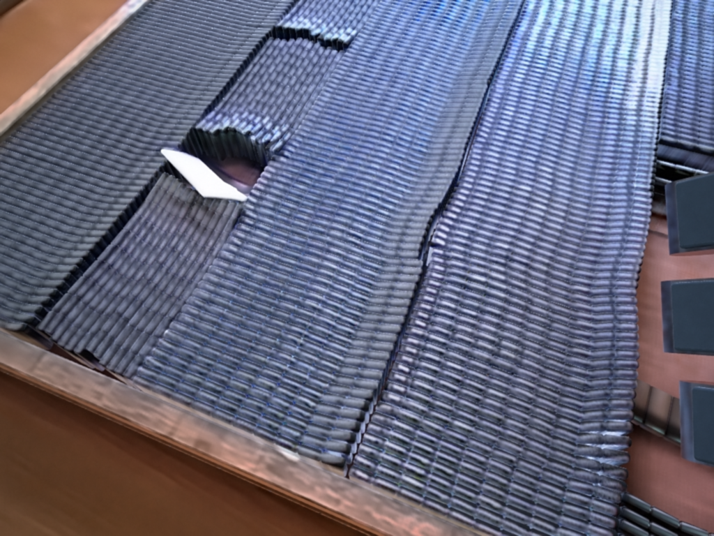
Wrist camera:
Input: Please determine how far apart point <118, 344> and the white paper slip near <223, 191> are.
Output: 0.075 meters
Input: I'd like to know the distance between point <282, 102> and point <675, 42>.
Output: Somewhere around 0.219 meters.
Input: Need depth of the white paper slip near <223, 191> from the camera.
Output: The depth is 0.211 meters.
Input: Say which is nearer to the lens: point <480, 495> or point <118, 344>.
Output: Looks like point <480, 495>.
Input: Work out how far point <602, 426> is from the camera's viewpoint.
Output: It's about 0.162 meters away.
